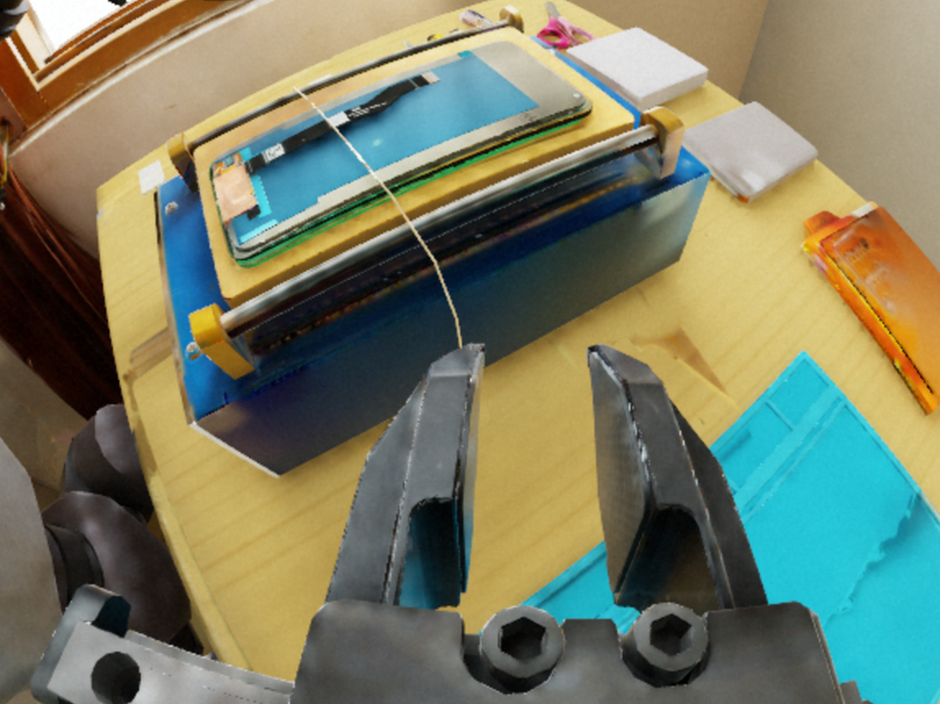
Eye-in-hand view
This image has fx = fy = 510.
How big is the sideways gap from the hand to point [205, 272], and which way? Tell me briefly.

0.145 m to the left, more or less.

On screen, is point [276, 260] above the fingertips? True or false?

True.

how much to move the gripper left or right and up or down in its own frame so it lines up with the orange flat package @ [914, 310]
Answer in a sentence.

Move the gripper 0.272 m to the right and 0.066 m down.

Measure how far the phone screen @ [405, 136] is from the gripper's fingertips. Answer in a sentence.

I'd put it at 0.130 m.

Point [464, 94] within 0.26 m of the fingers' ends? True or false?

true

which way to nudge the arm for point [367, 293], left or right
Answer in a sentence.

I'd say left.

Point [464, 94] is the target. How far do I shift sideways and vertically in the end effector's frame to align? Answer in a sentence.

To center point [464, 94] on the tool axis, the gripper moves 0.029 m to the left and 0.041 m up.

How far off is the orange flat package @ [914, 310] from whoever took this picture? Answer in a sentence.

That's 0.262 m.

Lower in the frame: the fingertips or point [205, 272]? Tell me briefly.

The fingertips are lower in the frame.

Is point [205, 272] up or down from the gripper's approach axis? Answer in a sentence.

To aim directly at point [205, 272], the end effector must shift, in its own frame, down.

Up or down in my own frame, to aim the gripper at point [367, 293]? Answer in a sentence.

In the end effector's frame, pointing straight at point [367, 293] requires the gripper to move down.

